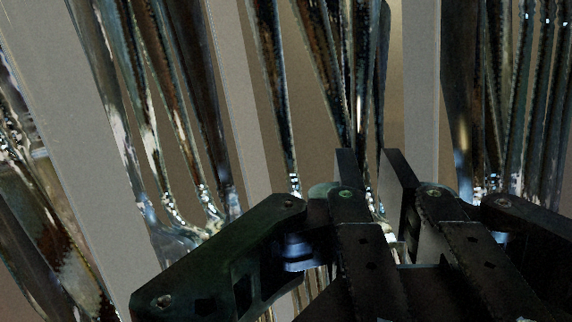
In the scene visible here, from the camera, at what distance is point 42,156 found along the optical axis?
181mm

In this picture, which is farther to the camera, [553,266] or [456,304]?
[553,266]

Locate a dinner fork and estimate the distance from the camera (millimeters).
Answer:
(163, 63), 172 millimeters

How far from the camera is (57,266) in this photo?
0.659ft

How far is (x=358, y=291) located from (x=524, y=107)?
12.2 cm

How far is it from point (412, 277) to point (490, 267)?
0.055 feet

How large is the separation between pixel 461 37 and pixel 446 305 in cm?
10.1

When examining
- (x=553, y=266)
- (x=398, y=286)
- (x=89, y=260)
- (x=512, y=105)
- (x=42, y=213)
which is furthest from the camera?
(x=89, y=260)

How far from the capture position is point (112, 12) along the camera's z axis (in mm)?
163

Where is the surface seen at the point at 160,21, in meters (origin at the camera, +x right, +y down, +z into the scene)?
(-0.051, -0.057, 0.166)

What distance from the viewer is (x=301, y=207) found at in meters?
0.120

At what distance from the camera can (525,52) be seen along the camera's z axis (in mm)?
152

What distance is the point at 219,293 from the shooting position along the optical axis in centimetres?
8.7

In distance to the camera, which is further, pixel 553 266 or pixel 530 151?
pixel 530 151

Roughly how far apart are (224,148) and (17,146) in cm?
9.0

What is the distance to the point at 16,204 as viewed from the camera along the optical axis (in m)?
0.184

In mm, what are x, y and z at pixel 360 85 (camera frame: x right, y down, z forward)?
(31, -31, 168)

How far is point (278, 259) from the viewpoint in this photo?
12.5 centimetres
